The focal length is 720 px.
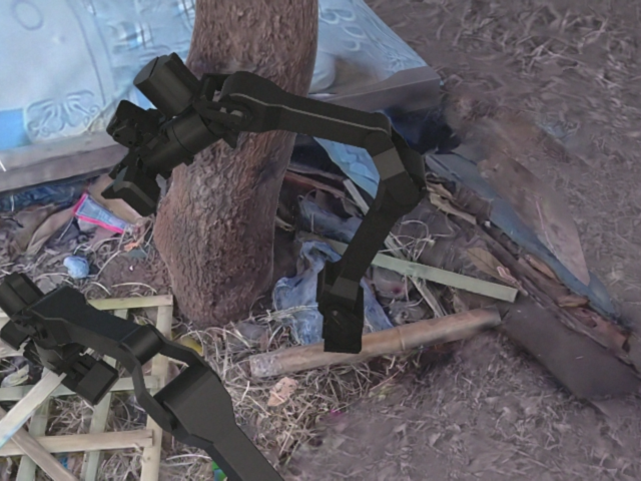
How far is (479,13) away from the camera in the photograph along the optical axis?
7.529 feet

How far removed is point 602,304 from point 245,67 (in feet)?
2.50

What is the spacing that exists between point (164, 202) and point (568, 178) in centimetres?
91.3

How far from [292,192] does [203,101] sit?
734 millimetres

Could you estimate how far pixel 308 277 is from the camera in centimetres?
142.3

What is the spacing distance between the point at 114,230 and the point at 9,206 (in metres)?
0.21

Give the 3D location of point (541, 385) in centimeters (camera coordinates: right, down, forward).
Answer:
(36.8, 24.1, 119.5)

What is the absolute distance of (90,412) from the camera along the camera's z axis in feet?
4.03

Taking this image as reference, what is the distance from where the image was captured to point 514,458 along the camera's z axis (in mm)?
1134

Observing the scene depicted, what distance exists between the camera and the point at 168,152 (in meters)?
0.98

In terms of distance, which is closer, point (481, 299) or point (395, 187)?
point (395, 187)

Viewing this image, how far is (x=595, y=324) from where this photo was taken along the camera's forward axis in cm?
128.9

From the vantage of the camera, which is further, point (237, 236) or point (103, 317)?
point (237, 236)

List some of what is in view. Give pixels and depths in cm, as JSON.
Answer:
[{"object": "pale green strip", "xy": [392, 264], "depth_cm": 145.1}, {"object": "pink wrapper", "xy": [91, 206], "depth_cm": 156.0}, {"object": "wooden pole", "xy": [272, 365], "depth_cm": 130.6}]

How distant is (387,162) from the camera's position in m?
0.97

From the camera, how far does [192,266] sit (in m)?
1.31

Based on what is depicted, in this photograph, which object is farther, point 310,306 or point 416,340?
point 310,306

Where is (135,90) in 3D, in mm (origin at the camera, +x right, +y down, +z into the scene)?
(-382, -310, 1507)
